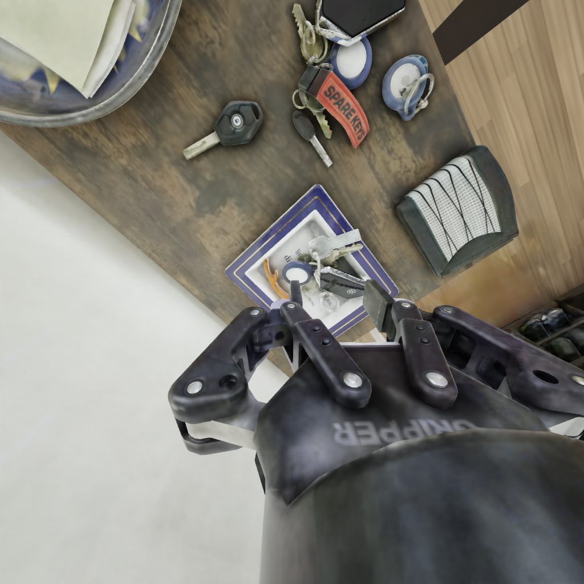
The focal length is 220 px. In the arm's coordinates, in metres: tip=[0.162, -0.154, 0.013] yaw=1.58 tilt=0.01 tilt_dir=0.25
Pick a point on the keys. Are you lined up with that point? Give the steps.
Keys: pixel (329, 281)
Going straight down, the gripper lands at: (319, 261)
Error right in the image ≈ 0.016 m
Error up in the image ≈ -0.028 m
Image right, in the arm's axes = (cos(yaw), sin(yaw)) = (cos(1.58), sin(1.58)) = (-0.009, 1.000)
Image up, in the arm's axes = (-sin(yaw), cos(yaw)) = (-1.000, -0.009)
Move = error right · image right + error up · image up = 0.016 · (-0.009, 1.000) + (-0.028) · (-1.000, -0.009) = (0.028, 0.016) m
Goal = tip + move = (0.162, -0.154) + (0.028, 0.016) = (0.190, -0.138) m
Distance to move = √(0.028² + 0.016²) = 0.032 m
Lined up (within 0.02 m)? 0.032 ≥ 0.02, so no
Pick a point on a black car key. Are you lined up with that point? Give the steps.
Black car key: pixel (240, 128)
Going straight down, the gripper lands at: (319, 261)
Error right in the image ≈ -0.077 m
Error up in the image ≈ 0.121 m
Image right, in the arm's axes = (cos(yaw), sin(yaw)) = (cos(1.58), sin(1.58)) = (-0.009, 1.000)
Image up, in the arm's axes = (-sin(yaw), cos(yaw)) = (-1.000, -0.009)
Move = error right · image right + error up · image up = -0.077 · (-0.009, 1.000) + 0.121 · (-1.000, -0.009) = (-0.120, -0.078) m
Goal = tip + move = (0.162, -0.154) + (-0.120, -0.078) = (0.042, -0.232) m
Distance to move = √((-0.120)² + (-0.078)²) = 0.143 m
Lined up (within 0.02 m)? 0.143 ≥ 0.02, so no
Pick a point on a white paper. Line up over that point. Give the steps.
White paper: pixel (112, 44)
Going straight down, the gripper lands at: (319, 261)
Error right in the image ≈ -0.173 m
Error up in the image ≈ 0.174 m
Image right, in the arm's axes = (cos(yaw), sin(yaw)) = (cos(1.58), sin(1.58)) = (-0.009, 1.000)
Image up, in the arm's axes = (-sin(yaw), cos(yaw)) = (-1.000, -0.009)
Move = error right · image right + error up · image up = -0.173 · (-0.009, 1.000) + 0.174 · (-1.000, -0.009) = (-0.172, -0.175) m
Goal = tip + move = (0.162, -0.154) + (-0.172, -0.175) = (-0.010, -0.329) m
Distance to move = √((-0.172)² + (-0.175)²) = 0.245 m
Lined up already (within 0.02 m)? 0.245 ≥ 0.02, so no
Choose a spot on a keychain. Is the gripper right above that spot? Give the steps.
Keychain: pixel (398, 89)
Going straight down, the gripper lands at: (319, 261)
Error right in the image ≈ 0.068 m
Error up in the image ≈ 0.150 m
Image right, in the arm's axes = (cos(yaw), sin(yaw)) = (cos(1.58), sin(1.58)) = (-0.009, 1.000)
Image up, in the arm's axes = (-sin(yaw), cos(yaw)) = (-1.000, -0.009)
Move = error right · image right + error up · image up = 0.068 · (-0.009, 1.000) + 0.150 · (-1.000, -0.009) = (-0.151, 0.067) m
Goal = tip + move = (0.162, -0.154) + (-0.151, 0.067) = (0.011, -0.087) m
Distance to move = √((-0.151)² + 0.067²) = 0.165 m
Lined up (within 0.02 m)? 0.165 ≥ 0.02, so no
